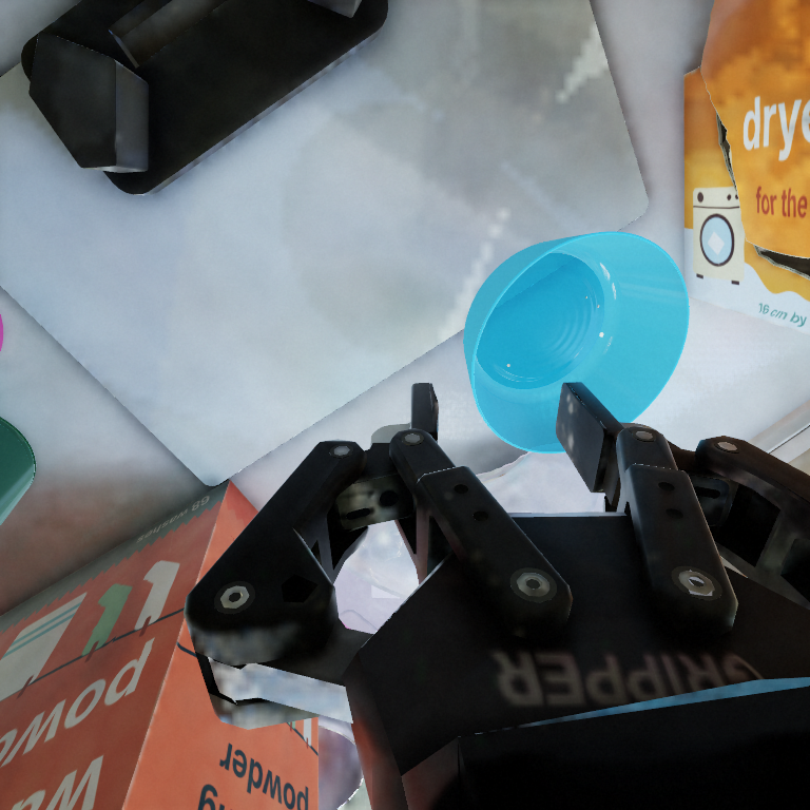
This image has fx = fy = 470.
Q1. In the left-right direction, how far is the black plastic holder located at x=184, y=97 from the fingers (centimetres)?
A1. left: 12.2

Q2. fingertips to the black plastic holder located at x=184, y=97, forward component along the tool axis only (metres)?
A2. 0.072

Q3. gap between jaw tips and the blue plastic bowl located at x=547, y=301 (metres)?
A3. 0.124

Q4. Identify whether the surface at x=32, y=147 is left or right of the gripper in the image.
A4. left

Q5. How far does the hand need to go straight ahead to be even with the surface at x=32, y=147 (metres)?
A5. 0.074

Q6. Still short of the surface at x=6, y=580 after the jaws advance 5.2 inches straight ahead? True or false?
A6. false

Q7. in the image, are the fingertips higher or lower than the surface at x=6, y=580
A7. higher

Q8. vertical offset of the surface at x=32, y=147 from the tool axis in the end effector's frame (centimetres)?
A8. up: 8.8

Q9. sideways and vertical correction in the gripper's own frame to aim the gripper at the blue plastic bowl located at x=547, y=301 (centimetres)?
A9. right: 5.0, up: 1.2

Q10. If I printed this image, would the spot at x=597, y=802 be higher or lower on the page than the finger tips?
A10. lower

